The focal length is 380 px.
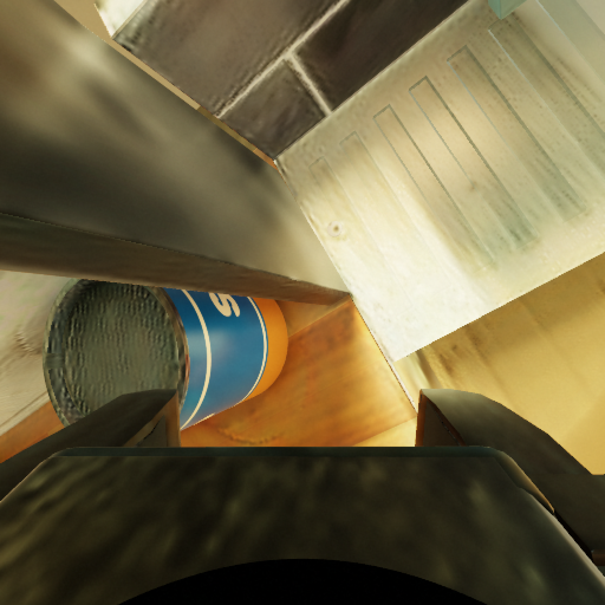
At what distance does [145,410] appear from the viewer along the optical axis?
7.4 centimetres

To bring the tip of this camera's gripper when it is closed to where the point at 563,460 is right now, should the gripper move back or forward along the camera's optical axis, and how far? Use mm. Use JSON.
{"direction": "back", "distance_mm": 34}

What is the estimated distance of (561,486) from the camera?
0.049m

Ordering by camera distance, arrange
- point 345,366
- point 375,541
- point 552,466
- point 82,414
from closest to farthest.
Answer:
point 375,541 → point 552,466 → point 82,414 → point 345,366

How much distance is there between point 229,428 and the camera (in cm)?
20.6

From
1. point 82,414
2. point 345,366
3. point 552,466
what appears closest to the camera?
point 552,466

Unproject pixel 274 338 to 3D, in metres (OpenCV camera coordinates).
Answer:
(-0.013, 0.017, 0.178)

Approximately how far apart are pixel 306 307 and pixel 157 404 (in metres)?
0.117

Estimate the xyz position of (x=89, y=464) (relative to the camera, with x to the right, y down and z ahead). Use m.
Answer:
(-0.011, 0.009, 0.021)

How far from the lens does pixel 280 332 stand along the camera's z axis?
184 mm

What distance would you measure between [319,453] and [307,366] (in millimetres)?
168

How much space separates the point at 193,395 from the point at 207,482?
0.114 metres

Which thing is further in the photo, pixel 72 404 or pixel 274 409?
pixel 274 409

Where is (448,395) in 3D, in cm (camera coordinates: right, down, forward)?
(3.1, 2.0, 8.0)

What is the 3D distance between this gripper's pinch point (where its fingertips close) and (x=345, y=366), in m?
0.093

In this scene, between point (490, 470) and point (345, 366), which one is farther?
point (345, 366)

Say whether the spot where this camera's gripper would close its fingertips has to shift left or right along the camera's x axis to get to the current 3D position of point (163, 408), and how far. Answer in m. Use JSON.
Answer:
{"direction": "left", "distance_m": 0.026}

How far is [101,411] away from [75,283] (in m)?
0.081

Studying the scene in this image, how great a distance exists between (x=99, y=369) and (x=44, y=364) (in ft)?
0.079

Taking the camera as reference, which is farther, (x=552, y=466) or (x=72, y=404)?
(x=72, y=404)

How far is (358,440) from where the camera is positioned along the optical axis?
0.587ft

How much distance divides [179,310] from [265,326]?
0.053m

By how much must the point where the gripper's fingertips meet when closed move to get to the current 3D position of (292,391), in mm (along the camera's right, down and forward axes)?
(-4, 15, 101)

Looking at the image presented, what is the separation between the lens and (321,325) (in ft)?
0.608

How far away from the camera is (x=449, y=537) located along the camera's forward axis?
1.6cm

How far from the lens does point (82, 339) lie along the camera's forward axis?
141 millimetres

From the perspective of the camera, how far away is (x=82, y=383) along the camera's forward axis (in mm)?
141
